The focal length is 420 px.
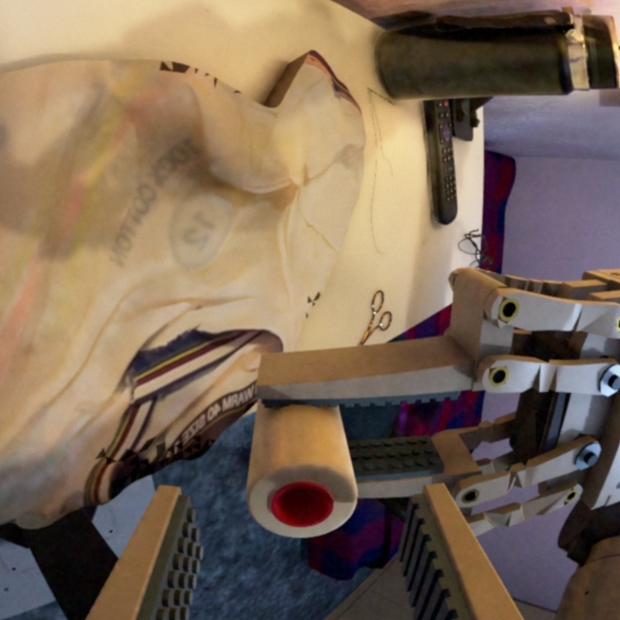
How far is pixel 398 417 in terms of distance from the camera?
1549 millimetres

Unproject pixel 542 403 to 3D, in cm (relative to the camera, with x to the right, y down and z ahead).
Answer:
(7.5, 3.3, 12.1)

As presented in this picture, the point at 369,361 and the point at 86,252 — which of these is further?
the point at 86,252

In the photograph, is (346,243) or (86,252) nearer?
(86,252)

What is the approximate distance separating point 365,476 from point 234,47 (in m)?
0.283

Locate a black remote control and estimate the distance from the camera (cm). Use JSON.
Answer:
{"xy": [442, 132], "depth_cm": 48.4}

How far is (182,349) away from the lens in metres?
0.276

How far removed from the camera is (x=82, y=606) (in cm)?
40.9

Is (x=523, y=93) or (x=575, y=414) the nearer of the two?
(x=575, y=414)

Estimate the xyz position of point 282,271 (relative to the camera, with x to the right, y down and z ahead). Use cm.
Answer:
(-2.1, -2.9, 31.4)

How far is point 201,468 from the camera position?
1.318 m

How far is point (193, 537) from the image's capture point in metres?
0.073

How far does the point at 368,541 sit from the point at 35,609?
1.361 meters

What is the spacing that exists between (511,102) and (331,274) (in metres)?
0.646

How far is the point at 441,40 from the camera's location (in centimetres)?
32.8

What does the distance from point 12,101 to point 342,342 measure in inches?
14.24

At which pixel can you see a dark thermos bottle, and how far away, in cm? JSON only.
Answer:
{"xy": [544, 69], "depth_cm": 28.4}

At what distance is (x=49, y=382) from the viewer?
179 mm

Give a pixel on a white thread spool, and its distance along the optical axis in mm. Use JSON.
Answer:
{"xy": [302, 497], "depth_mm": 99}

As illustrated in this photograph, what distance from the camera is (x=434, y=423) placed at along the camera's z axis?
1.774 meters
